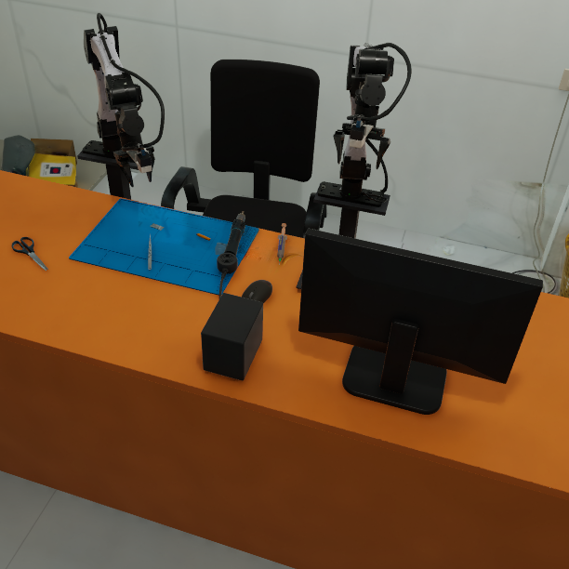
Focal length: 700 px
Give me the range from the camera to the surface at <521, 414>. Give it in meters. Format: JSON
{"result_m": 1.59}
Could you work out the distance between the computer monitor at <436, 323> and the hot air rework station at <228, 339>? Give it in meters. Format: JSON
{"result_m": 0.45}
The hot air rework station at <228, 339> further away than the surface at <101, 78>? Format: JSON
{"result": false}
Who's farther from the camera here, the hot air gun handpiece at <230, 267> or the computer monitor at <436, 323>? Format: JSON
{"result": "hot air gun handpiece"}
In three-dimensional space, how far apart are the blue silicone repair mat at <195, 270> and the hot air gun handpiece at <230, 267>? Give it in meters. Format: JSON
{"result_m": 0.10}
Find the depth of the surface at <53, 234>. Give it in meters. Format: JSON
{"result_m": 1.99}
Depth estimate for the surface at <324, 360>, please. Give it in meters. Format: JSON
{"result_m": 1.68}
